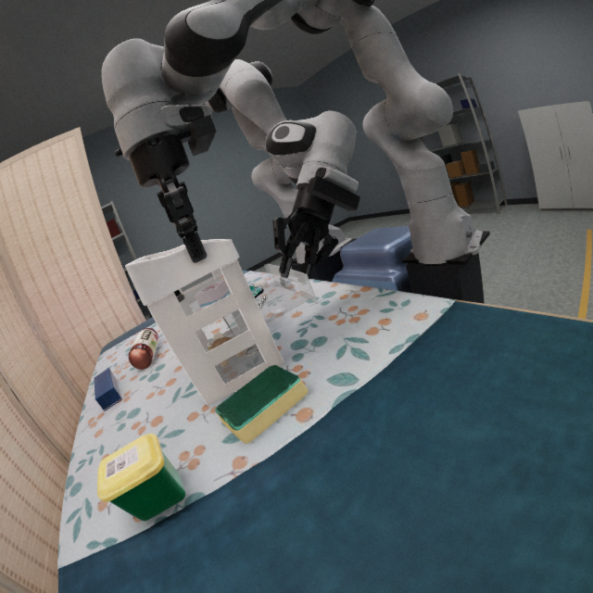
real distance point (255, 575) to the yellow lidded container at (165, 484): 13.7 centimeters
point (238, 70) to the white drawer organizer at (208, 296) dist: 57.1 centimeters
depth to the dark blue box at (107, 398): 52.2 centimeters
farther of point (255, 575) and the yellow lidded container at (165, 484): the yellow lidded container at (165, 484)
